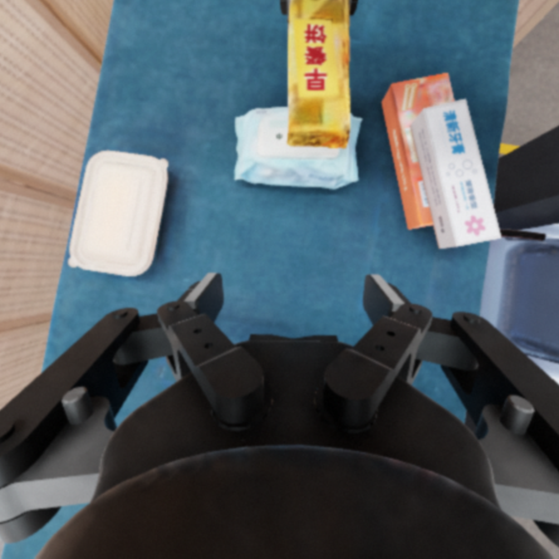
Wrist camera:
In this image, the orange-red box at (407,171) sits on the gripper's right.
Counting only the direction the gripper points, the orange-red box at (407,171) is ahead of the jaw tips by two hundred sixty-two millimetres.
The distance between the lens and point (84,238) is three hundred eighty millimetres.
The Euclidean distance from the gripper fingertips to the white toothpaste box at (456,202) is two hundred ninety-five millimetres.
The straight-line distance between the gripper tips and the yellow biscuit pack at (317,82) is one hundred ninety-five millimetres.
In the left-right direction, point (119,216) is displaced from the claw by two hundred sixty-nine millimetres to the left.
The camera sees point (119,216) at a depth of three hundred eighty millimetres.
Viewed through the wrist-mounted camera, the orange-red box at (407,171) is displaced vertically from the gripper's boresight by seventy-one millimetres up.
